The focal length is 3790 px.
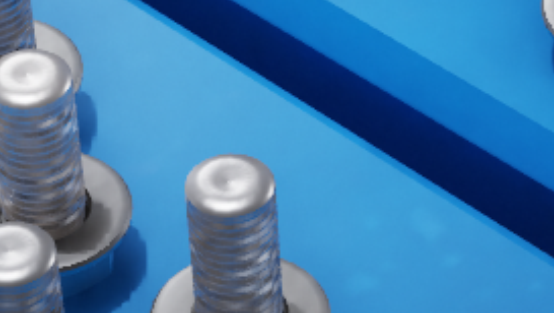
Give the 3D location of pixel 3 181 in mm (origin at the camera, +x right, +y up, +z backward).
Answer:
(-50, -5, -699)

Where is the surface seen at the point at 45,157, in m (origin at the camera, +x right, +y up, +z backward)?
(-0.042, 0.000, -0.691)

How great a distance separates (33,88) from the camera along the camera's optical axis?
0.684m

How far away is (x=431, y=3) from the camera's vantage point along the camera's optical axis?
76.6 centimetres

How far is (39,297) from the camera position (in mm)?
655

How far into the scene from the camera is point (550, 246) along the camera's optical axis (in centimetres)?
74.7

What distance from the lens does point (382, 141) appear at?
769 millimetres

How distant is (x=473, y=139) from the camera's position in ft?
2.448

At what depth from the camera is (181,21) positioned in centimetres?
79.8

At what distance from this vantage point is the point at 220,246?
2.183ft

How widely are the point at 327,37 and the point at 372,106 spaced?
0.66 inches

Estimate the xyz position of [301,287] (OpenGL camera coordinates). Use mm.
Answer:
(4, -24, -693)

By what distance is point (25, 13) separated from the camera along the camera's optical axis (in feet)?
2.373
